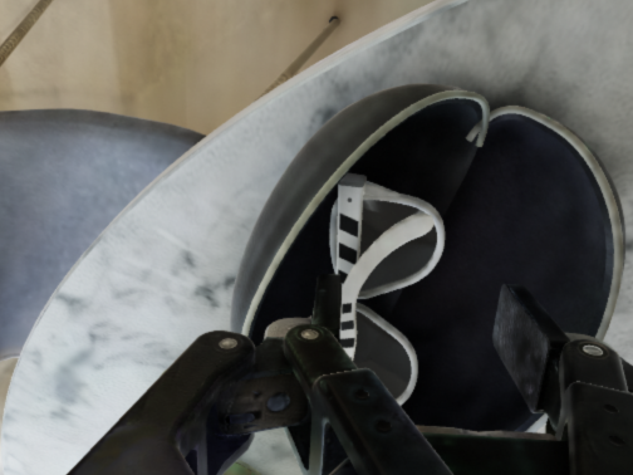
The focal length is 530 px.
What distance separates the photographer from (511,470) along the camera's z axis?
0.09m

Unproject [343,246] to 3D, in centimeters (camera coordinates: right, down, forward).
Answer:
(1.0, 0.4, 19.5)

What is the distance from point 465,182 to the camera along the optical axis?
19.3 cm

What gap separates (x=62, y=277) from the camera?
700 mm

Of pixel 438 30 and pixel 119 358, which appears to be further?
pixel 119 358

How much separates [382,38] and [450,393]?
15.8 centimetres

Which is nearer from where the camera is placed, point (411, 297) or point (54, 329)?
point (411, 297)

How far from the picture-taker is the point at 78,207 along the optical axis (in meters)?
0.62

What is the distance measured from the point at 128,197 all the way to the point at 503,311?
0.51 meters

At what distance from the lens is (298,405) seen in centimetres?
12.1

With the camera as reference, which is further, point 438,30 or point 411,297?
point 411,297

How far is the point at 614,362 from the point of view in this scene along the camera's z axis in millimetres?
116

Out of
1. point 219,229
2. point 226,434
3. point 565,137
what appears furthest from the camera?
point 219,229

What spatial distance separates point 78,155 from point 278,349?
51.8 centimetres

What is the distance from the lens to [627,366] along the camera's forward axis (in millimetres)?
126

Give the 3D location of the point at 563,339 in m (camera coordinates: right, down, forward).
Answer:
(0.061, 0.025, 0.130)

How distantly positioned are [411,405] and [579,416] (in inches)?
6.59

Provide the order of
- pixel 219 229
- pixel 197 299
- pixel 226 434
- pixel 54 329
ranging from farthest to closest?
pixel 54 329 → pixel 197 299 → pixel 219 229 → pixel 226 434

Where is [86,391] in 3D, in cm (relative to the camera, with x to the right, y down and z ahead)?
(-13.5, 9.0, 30.7)

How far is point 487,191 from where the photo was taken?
19.5 cm

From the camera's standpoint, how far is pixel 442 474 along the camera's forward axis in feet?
0.25

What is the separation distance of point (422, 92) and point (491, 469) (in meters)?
0.10
